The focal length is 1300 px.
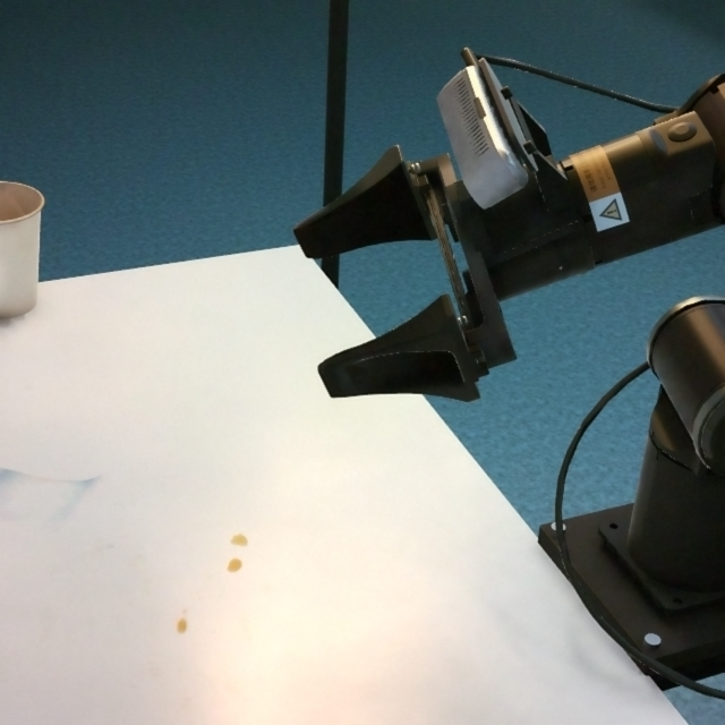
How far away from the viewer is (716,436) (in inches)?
26.34

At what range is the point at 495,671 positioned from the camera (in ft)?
2.352

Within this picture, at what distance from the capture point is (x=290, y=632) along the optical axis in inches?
28.95

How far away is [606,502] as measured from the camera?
208.5 centimetres

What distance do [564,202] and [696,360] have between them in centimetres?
13.8

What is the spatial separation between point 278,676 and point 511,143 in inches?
12.49

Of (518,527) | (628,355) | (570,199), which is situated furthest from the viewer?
(628,355)

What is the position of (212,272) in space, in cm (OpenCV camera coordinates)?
(-12.6, -7.6, 109.8)

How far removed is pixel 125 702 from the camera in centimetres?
68.5

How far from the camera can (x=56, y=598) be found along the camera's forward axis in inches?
29.55

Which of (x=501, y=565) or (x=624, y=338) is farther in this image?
(x=624, y=338)

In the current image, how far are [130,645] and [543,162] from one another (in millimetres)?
349

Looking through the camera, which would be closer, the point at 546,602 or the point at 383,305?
the point at 546,602

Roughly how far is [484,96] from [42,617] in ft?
1.258

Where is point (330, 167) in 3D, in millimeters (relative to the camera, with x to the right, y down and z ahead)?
(-36, -221, 1475)

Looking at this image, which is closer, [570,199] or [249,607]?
[570,199]

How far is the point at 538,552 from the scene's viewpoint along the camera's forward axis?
80.5 centimetres

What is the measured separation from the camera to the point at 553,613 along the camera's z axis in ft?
2.488

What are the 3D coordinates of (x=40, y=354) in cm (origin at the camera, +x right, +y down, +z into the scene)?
(-24.1, -0.6, 97.6)

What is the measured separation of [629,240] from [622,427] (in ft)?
5.519

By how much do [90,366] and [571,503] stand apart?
1.256 metres

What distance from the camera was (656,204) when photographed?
0.617 m

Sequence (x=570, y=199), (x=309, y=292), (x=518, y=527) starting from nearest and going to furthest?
(x=570, y=199) → (x=518, y=527) → (x=309, y=292)
